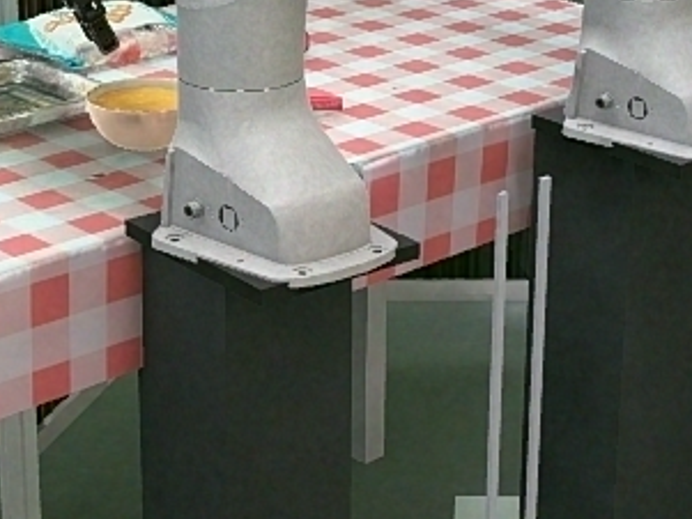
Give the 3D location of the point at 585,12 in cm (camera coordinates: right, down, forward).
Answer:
(24.2, -25.0, 199.6)

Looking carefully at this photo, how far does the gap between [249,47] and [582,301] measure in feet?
1.92

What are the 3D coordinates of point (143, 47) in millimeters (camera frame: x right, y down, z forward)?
(-232, -244, 2250)

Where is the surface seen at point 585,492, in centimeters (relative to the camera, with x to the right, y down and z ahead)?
(25.6, 25.0, 213.7)

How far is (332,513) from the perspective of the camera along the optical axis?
1.84 meters

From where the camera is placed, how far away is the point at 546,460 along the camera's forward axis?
2176 millimetres

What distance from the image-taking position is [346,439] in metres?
1.82

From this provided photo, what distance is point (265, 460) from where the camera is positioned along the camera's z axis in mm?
1762

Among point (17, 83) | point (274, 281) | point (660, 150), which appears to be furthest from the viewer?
point (17, 83)

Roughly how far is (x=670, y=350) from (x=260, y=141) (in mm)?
631

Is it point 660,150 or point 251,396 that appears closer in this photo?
point 251,396

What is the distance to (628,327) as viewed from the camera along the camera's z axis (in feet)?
6.67

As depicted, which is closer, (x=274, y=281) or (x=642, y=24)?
(x=274, y=281)

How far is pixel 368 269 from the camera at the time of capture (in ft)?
5.43

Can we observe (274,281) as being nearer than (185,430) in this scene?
Yes

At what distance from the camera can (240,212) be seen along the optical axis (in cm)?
165.1

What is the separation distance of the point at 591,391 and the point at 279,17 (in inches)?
25.49

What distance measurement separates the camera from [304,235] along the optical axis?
1632mm

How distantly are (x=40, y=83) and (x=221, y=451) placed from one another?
1.950 ft

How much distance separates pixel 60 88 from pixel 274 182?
564 millimetres

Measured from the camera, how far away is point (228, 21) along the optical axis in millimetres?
1629

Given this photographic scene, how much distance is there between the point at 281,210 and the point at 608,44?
49.6 centimetres

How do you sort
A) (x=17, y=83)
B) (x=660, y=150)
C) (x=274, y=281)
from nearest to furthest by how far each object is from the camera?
1. (x=274, y=281)
2. (x=660, y=150)
3. (x=17, y=83)
